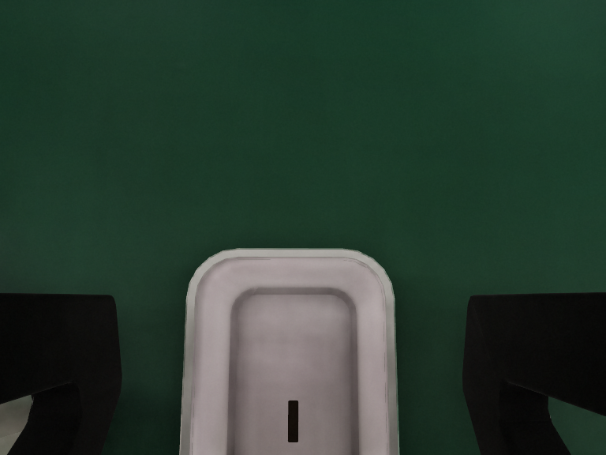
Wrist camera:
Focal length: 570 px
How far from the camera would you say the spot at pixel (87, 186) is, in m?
0.127 m
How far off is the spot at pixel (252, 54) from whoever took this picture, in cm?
13.3 cm
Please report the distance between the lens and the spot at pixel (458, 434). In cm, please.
11.6 cm
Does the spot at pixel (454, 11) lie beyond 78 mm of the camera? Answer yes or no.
yes
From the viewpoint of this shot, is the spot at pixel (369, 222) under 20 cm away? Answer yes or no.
yes
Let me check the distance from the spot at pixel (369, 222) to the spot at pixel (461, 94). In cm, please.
3.7 cm
